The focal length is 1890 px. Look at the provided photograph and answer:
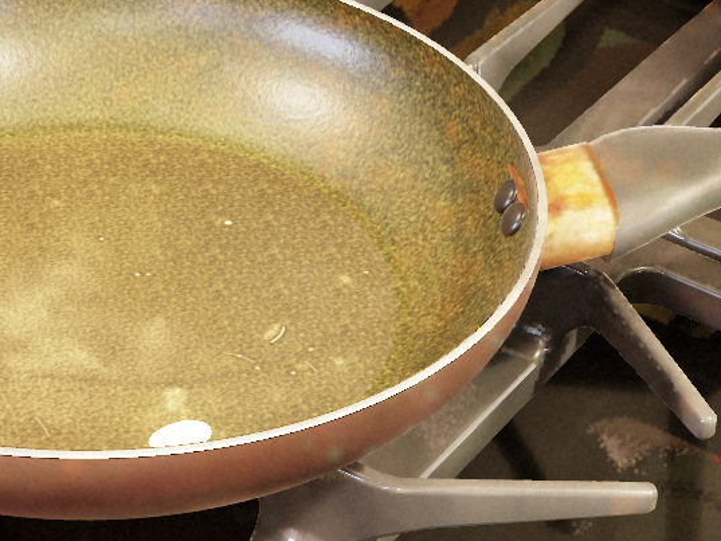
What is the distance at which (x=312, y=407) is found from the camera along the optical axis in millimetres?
422

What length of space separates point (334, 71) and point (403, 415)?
15.4 cm

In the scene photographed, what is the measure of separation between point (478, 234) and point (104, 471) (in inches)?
5.48

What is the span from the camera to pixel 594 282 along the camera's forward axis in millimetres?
479

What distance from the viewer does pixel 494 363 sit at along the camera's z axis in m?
0.490

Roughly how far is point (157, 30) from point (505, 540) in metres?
0.166

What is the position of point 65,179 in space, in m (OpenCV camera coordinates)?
(-0.075, -0.023, 0.489)

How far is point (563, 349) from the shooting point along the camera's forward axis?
0.499m

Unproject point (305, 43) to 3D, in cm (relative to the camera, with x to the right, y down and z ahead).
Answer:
(-1.5, -6.0, 50.9)

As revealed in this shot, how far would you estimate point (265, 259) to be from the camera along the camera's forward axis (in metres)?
0.467

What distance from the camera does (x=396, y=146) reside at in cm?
49.1

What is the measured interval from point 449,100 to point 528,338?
0.066 metres

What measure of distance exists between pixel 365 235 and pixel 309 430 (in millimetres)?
124

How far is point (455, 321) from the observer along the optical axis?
43.9 cm

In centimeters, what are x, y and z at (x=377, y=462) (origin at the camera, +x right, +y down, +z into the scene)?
(0.4, 4.6, 45.6)

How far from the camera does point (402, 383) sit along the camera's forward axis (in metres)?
0.372

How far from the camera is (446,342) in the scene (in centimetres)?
43.3
